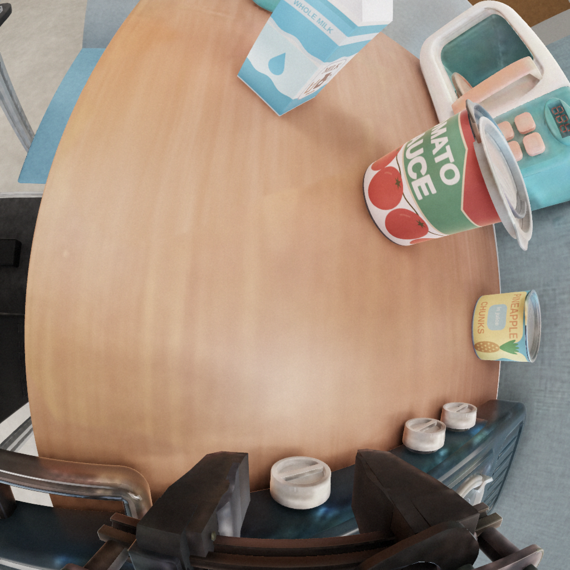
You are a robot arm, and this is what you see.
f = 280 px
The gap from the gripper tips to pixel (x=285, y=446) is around 4.5 centimeters.
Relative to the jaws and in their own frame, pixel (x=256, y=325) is 1.8 centimeters to the left, 5.5 centimeters up and 3.5 centimeters forward.
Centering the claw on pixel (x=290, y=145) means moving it 0.2 centimeters to the left and 15.2 centimeters up.
